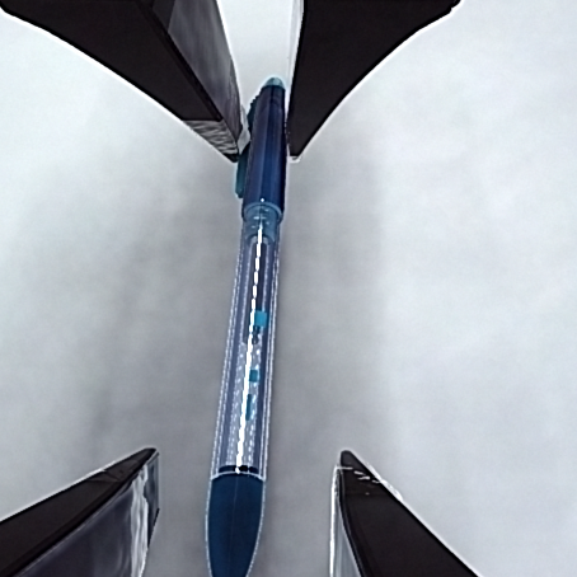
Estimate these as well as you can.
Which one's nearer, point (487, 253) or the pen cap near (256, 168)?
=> the pen cap near (256, 168)
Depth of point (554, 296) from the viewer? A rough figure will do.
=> 18 cm
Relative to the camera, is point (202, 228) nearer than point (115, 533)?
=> no
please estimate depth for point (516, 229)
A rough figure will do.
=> 20 cm
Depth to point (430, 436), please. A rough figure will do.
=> 15 cm
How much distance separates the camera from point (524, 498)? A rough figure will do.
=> 14 cm
